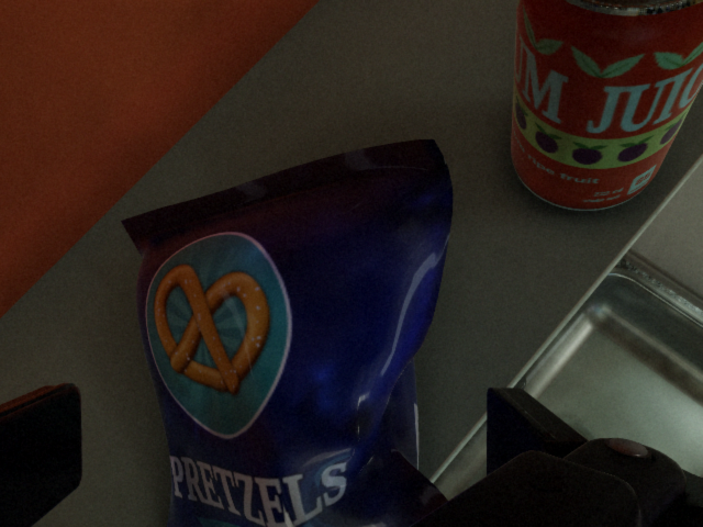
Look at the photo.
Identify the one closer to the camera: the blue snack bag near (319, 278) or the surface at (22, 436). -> The surface at (22, 436) is nearer the lens.
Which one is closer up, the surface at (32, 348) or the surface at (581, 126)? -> Pretty sure it's the surface at (581, 126).
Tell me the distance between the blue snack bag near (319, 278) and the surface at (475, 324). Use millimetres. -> 84 mm or so.
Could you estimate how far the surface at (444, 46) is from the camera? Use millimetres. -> 264 mm from the camera.
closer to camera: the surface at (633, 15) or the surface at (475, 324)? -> Going with the surface at (633, 15).
